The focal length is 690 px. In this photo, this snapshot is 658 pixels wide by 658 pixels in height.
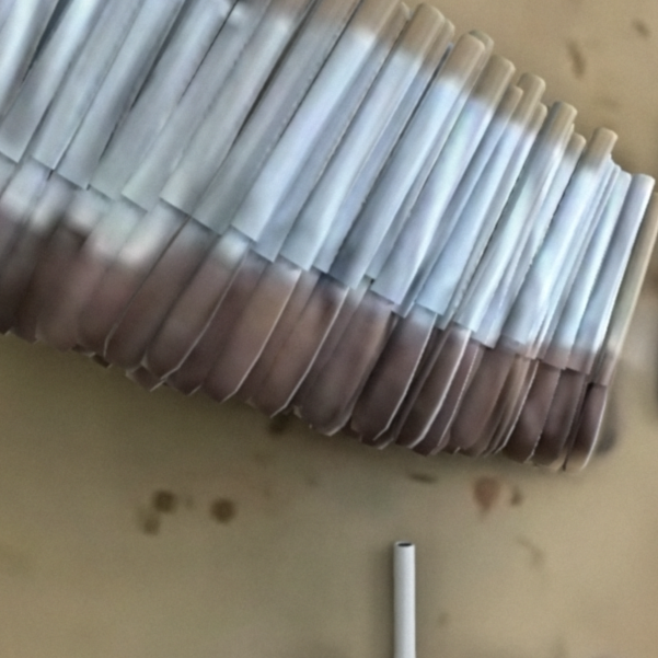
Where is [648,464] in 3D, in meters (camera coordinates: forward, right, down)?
(0.148, 0.072, 0.031)

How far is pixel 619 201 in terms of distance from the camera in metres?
0.139

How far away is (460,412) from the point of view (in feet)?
0.428

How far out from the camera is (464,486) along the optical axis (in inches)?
5.94

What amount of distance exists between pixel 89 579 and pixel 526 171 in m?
0.128

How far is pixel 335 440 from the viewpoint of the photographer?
153mm

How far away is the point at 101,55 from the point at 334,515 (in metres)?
0.101

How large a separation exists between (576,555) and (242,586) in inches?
3.00

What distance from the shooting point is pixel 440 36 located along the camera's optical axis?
10.5cm

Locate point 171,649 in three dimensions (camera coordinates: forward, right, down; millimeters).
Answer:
(156, -36, 74)

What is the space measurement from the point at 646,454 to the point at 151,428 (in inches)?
4.35

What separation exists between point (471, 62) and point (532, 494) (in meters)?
0.092

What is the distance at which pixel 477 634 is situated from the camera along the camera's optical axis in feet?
0.497

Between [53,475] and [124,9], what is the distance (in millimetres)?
101

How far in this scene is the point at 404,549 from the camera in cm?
14.7

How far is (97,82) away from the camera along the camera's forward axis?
4.01 inches

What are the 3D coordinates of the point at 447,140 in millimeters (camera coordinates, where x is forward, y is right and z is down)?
(115, 20, -31)

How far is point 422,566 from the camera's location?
0.499 ft
